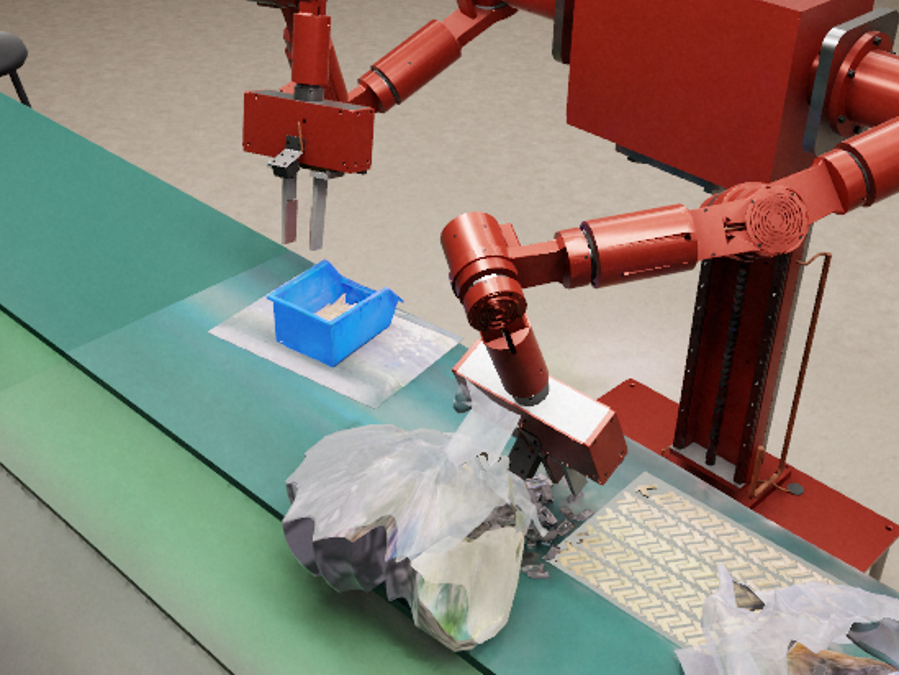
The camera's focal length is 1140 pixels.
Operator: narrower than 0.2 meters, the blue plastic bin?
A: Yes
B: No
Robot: A: Yes
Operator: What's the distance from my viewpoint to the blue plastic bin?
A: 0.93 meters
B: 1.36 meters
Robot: B: 1.36 meters
